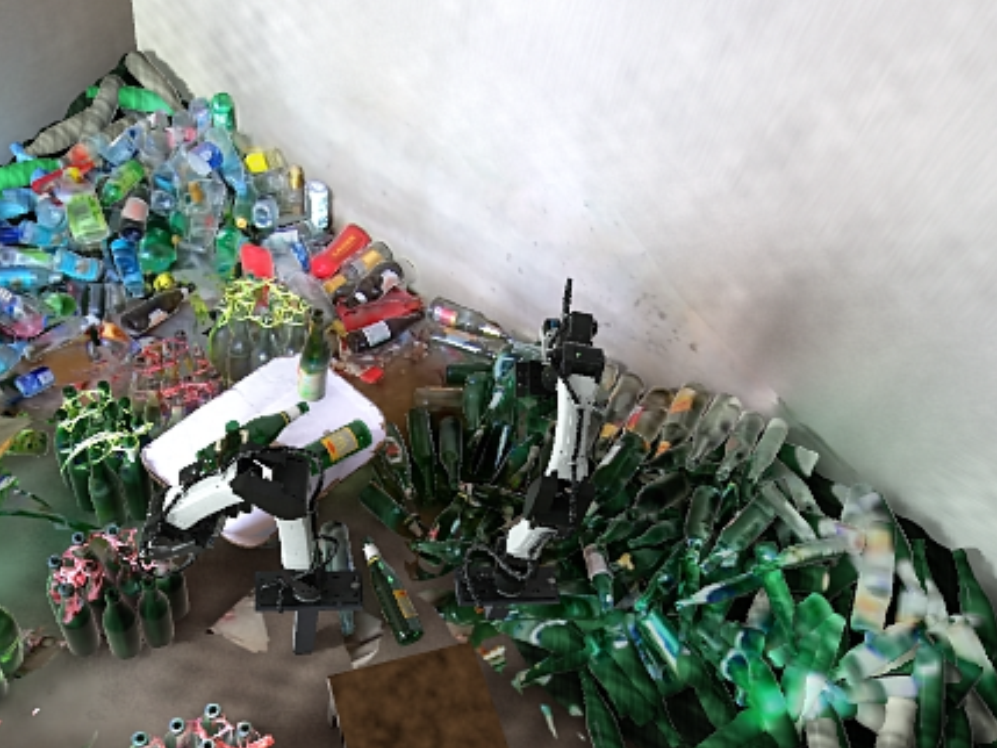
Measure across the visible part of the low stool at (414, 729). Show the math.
Physical size ≈ 30.1 cm
Endpoints: (344, 747), (494, 709)
Size in the image = √((494 − 344)² + (747 − 709)²) = 155 px
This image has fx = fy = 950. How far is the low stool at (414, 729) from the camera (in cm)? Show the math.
Distance from the camera = focal length × physical size / size in the image = 950 × 30.1 / 155 = 184.5 cm
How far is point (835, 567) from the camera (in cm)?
209.4
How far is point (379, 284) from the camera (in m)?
2.627
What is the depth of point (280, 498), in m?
1.505
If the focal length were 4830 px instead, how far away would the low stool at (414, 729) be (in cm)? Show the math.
Distance from the camera = focal length × physical size / size in the image = 4830 × 30.1 / 155 = 938.0 cm
